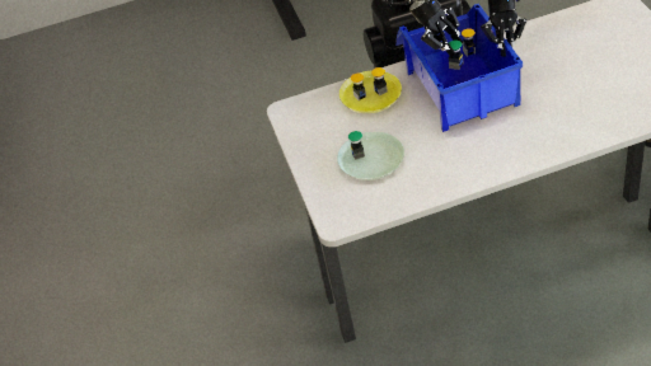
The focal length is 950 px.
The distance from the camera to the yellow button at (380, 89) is 2.84 metres.
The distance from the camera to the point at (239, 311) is 3.29 metres.
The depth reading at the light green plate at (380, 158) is 2.66 metres.
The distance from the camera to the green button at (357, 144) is 2.64 metres.
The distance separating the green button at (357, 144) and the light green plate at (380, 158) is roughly 0.08 metres.
